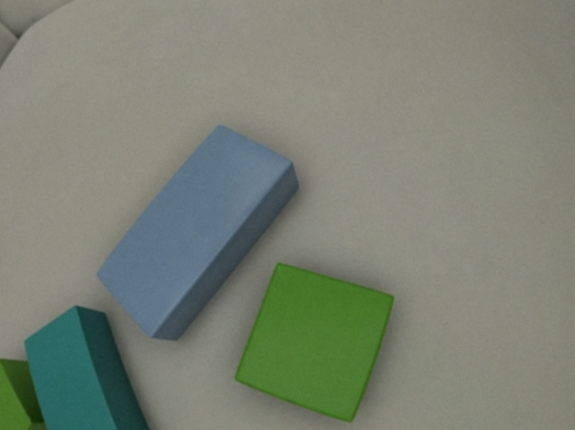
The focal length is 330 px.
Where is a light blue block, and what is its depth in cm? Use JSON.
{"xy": [221, 199], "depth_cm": 8.4}
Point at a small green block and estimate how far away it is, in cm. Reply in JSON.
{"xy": [290, 350], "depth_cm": 6.7}
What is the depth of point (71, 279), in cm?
11.0
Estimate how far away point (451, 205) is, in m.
0.080
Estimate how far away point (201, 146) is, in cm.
9.2
